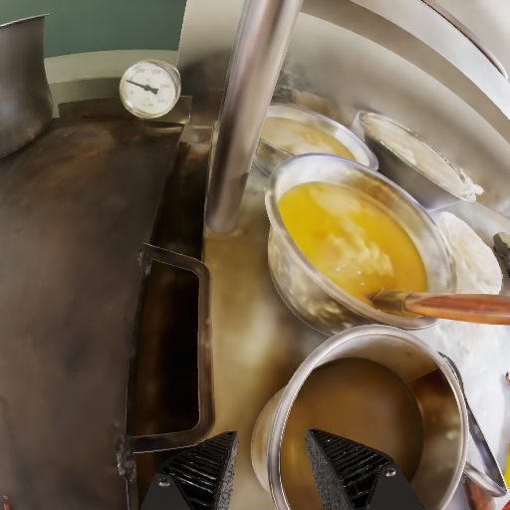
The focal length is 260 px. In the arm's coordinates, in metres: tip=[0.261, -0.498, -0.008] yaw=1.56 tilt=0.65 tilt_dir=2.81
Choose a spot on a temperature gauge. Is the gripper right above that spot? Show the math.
Temperature gauge: pixel (152, 91)
Spot straight below the gripper: (243, 431)
Offset right in the picture ≈ -0.164 m
Offset up in the picture ≈ 0.367 m
Picture right, in the arm's axes = (cos(yaw), sin(yaw)) = (cos(1.56), sin(1.56)) = (0.011, 1.000)
Picture up, in the arm's axes = (-sin(yaw), cos(yaw)) = (-1.000, 0.011)
Move = offset right × picture right + offset up × picture up = -0.164 × (0.011, 1.000) + 0.367 × (-1.000, 0.011) = (-0.369, -0.160) m
Goal = tip + move = (0.261, -0.498) + (-0.369, -0.160) = (-0.108, -0.658) m
Length of the move = √((-0.369)² + (-0.160)²) = 0.402 m
Lined up (within 0.02 m)? 0.402 ≥ 0.02, so no
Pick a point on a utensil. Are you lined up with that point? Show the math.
Utensil: pixel (460, 304)
Spot straight below the gripper: (243, 431)
Offset right in the picture ≈ 0.132 m
Offset up in the picture ≈ 0.065 m
Picture right, in the arm's axes = (cos(yaw), sin(yaw)) = (cos(1.56), sin(1.56)) = (0.011, 1.000)
Picture up, in the arm's axes = (-sin(yaw), cos(yaw)) = (-1.000, 0.011)
Move = offset right × picture right + offset up × picture up = 0.132 × (0.011, 1.000) + 0.065 × (-1.000, 0.011) = (-0.064, 0.133) m
Goal = tip + move = (0.261, -0.498) + (-0.064, 0.133) = (0.197, -0.365) m
Length of the move = √((-0.064)² + 0.133²) = 0.148 m
Lined up (within 0.02 m)? 0.148 ≥ 0.02, so no
